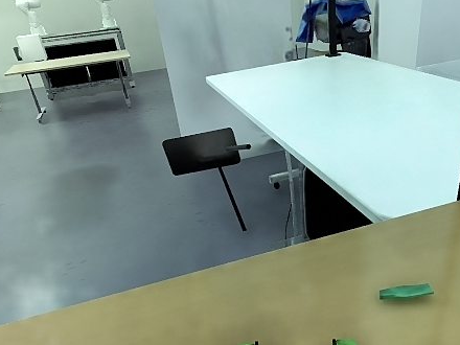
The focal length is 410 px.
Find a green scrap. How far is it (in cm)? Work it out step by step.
Location: (399, 291)
Endpoints: (379, 294), (431, 289)
Apparent size = sqrt((431 - 379)^2 + (294 - 289)^2) = 52 px
Real size ≈ 2.5 cm
Depth = focal length * real size / apparent size = 410 * 2.5 / 52 = 19.7 cm
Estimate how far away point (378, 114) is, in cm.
100.7
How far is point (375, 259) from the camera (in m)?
0.225
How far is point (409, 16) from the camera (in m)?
1.746
